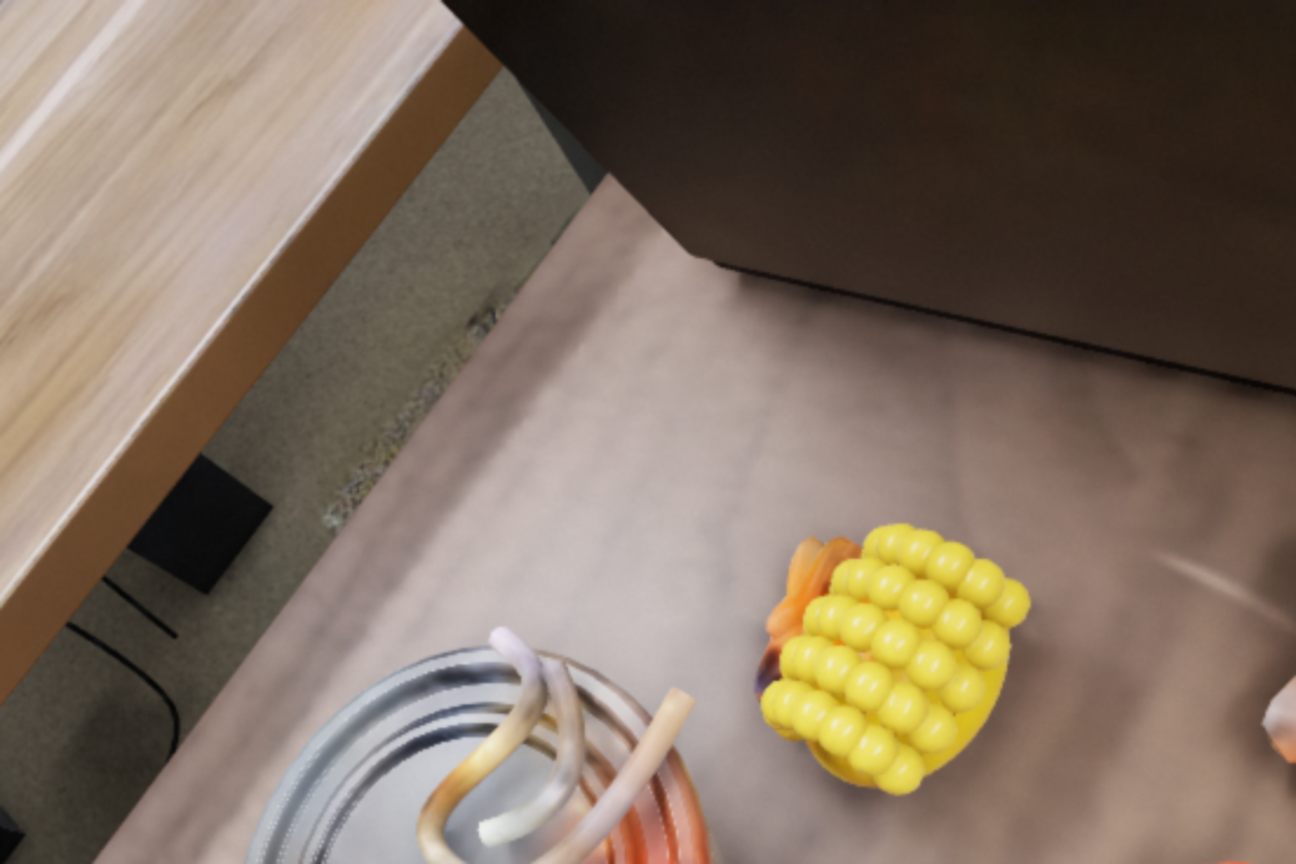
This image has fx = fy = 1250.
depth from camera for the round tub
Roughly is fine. 31 cm
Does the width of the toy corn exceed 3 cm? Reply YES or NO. YES
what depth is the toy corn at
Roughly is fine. 30 cm
